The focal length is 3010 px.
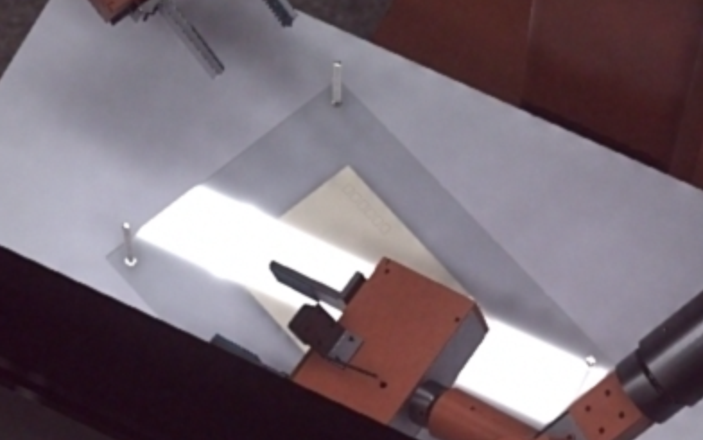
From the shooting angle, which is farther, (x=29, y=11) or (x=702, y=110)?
(x=29, y=11)

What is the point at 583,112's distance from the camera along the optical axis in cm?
249.5

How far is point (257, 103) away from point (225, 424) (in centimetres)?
152.9

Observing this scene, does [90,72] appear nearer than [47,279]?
No

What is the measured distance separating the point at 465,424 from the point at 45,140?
1.604 feet

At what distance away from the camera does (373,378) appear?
2170 millimetres

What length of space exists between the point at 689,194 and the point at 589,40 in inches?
5.91

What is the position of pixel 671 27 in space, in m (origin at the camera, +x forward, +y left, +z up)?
(2.307, -0.245, 0.147)

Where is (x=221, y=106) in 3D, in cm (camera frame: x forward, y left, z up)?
(244.3, 10.5, 9.1)

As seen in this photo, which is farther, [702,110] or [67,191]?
[702,110]

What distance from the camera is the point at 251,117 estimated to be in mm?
2439

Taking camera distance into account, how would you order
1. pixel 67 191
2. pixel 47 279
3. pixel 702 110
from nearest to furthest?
1. pixel 47 279
2. pixel 67 191
3. pixel 702 110

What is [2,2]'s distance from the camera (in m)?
3.27

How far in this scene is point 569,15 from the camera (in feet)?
7.76

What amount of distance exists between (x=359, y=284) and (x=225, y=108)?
0.28 m

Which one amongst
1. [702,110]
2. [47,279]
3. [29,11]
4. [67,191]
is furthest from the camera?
[29,11]

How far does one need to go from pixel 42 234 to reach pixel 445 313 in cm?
38.4

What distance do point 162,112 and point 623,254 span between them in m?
0.39

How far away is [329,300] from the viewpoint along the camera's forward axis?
224.3cm

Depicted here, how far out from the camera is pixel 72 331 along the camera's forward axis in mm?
946

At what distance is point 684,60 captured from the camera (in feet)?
7.70

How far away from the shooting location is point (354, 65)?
2459mm

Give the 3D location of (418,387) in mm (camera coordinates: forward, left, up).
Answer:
(2161, -48, -120)
